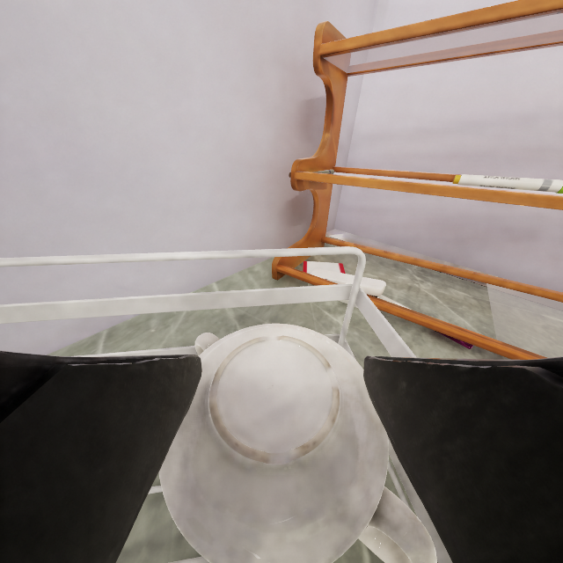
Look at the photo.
- Report the point-to-point distance between the white wire dish rack near (56, 307) and the orange brown wooden shelf near (515, 303). Answer in mm.
- about 484 mm
- How much is the distance from point (361, 402) to point (435, 23)? Answer in mm.
- about 335 mm
- Let me know the depth of the white wire dish rack near (56, 307). Answer in mm.
- about 134 mm
